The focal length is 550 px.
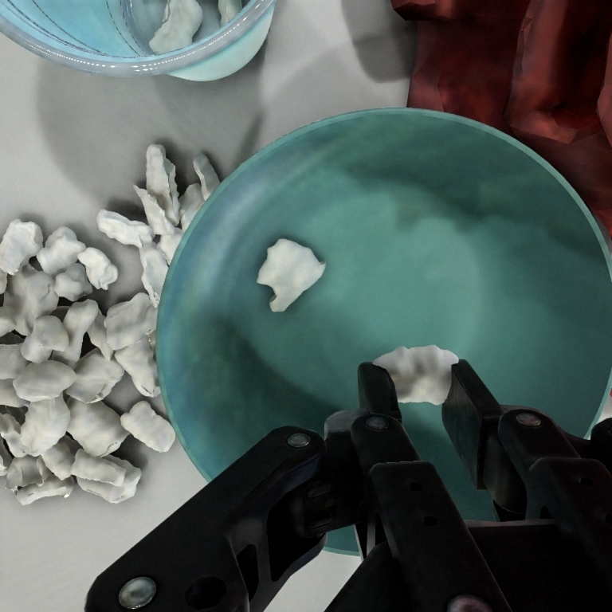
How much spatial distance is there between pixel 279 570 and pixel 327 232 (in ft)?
0.54

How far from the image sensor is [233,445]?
0.774ft

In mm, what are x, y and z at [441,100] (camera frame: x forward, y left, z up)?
(229, -57, 86)

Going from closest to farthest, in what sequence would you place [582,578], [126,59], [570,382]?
[582,578]
[126,59]
[570,382]

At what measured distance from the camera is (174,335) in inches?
8.31

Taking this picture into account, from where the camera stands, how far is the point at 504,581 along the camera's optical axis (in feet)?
0.27

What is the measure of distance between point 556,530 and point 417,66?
0.656 feet

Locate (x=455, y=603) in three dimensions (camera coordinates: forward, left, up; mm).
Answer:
(70, -19, -38)

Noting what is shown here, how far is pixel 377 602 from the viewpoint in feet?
0.26

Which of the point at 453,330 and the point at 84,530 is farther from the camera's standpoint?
the point at 84,530

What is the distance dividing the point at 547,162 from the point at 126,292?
0.617 ft

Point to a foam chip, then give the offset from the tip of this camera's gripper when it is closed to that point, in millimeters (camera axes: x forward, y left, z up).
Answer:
(291, 263), offset (76, 39, 45)

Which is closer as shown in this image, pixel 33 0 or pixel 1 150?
pixel 33 0

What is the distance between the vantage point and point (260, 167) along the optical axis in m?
0.20

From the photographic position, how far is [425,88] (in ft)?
0.76

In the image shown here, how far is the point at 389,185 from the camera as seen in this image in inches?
9.55

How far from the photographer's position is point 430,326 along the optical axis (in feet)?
0.88

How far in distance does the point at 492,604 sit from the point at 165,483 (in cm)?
24.4
